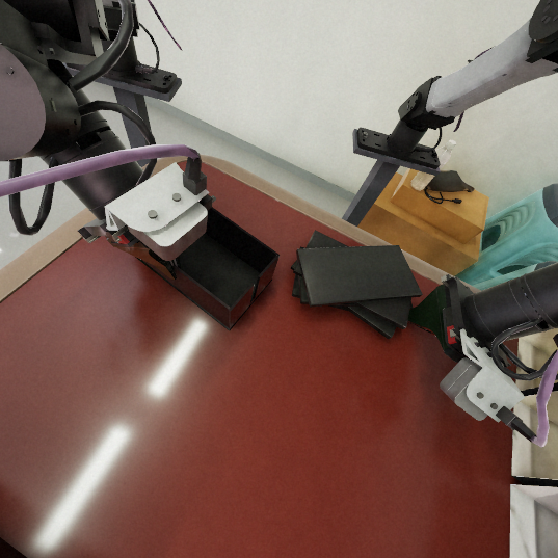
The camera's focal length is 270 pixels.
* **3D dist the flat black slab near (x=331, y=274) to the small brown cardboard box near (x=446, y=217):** 1043 millimeters.
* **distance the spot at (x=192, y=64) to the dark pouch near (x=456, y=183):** 1509 millimeters.
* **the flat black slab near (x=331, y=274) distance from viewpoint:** 374 millimeters.
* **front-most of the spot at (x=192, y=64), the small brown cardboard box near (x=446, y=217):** The small brown cardboard box near (x=446, y=217).
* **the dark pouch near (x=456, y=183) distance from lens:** 1190 millimeters.
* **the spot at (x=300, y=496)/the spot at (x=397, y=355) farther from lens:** The spot at (x=397, y=355).
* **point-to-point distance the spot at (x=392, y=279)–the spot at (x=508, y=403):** 184 millimeters.
